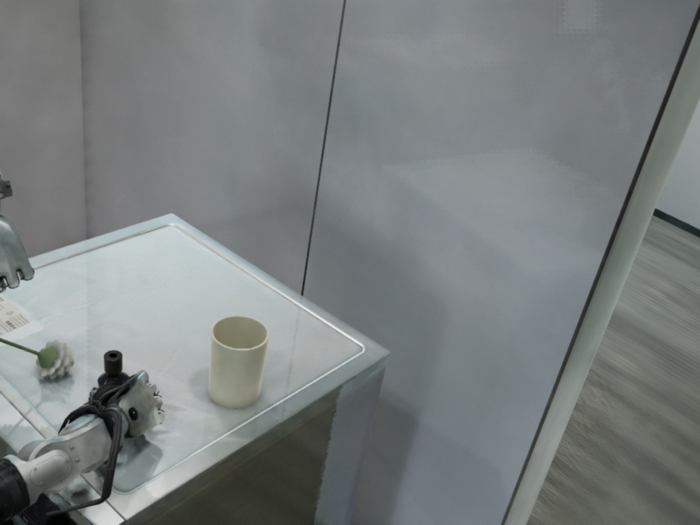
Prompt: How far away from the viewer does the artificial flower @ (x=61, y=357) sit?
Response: Somewhere near 1.06m.

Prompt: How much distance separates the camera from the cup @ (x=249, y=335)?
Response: The camera is 1.11m from the cup @ (x=249, y=335).

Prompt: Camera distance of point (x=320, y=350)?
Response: Close to 1.24m.

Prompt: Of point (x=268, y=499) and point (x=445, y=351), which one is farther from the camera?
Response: It's point (x=445, y=351).

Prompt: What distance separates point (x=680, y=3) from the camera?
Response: Roughly 0.99m from the viewpoint.

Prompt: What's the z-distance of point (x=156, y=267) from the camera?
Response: It's about 1.38m away.

